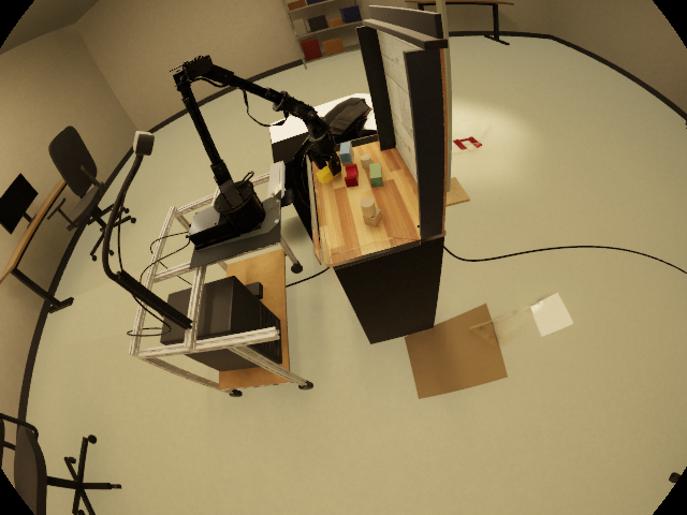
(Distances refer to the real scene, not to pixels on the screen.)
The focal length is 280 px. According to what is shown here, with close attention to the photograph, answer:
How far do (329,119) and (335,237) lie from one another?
2.047 ft

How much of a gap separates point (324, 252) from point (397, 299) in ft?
0.875

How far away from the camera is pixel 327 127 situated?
0.587m

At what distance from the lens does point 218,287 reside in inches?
26.59

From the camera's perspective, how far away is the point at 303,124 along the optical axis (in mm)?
1059

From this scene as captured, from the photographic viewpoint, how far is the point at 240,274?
42.96 inches

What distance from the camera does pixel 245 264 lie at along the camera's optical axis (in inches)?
43.95

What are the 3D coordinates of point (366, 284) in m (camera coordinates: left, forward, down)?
(-0.053, 0.635, 0.063)

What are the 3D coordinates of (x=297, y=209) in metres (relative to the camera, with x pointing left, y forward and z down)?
(0.181, 1.081, -0.190)

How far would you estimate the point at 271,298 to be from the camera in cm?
98.5

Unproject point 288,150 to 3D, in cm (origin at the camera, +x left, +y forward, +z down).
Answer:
(20.5, 96.1, -39.6)

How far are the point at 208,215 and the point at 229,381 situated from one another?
56.8cm

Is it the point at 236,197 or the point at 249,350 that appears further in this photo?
the point at 249,350

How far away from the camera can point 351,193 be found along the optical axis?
65.6 cm

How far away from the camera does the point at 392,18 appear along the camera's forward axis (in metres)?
0.336

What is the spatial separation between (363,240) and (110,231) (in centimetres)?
46.7

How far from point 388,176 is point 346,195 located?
0.117 meters

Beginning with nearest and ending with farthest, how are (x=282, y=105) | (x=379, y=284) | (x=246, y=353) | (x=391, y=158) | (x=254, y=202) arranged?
(x=282, y=105) → (x=246, y=353) → (x=254, y=202) → (x=379, y=284) → (x=391, y=158)

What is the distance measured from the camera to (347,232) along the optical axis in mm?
587

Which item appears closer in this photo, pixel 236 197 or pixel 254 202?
pixel 236 197

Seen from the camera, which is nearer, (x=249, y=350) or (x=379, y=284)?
(x=249, y=350)

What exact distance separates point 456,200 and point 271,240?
99.8cm

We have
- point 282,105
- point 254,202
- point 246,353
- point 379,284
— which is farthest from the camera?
point 379,284
